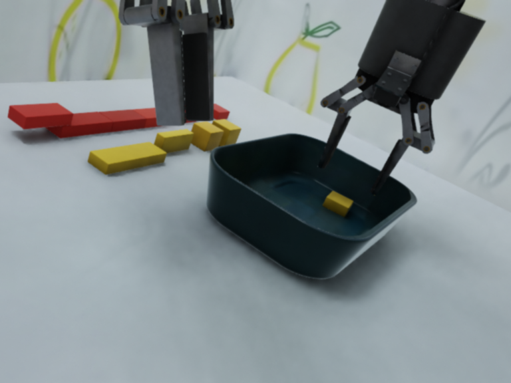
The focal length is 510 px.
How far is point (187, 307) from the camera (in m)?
0.358
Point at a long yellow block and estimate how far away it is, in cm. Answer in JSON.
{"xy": [144, 157], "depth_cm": 52.7}
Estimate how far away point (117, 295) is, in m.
0.345
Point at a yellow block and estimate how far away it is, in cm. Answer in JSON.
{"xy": [344, 207], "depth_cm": 58.1}
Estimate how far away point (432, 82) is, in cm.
49.3
